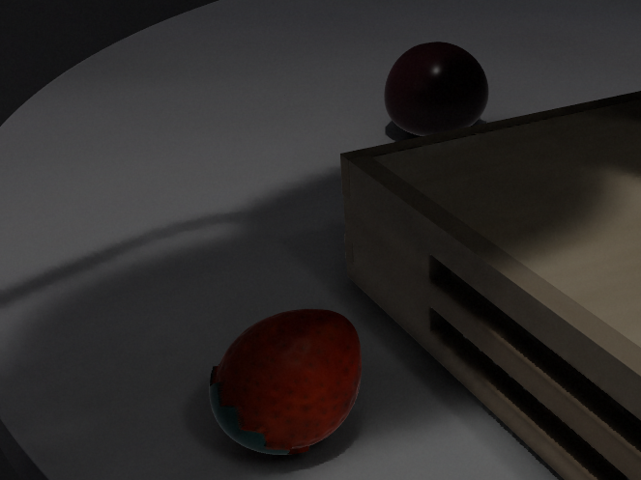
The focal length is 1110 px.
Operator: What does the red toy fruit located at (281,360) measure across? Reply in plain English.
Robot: roughly 4.6 centimetres
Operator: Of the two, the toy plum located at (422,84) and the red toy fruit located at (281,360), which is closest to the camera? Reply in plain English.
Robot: The red toy fruit is nearer the lens.
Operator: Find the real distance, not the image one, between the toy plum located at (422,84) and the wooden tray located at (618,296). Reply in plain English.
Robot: It's about 26.5 centimetres.
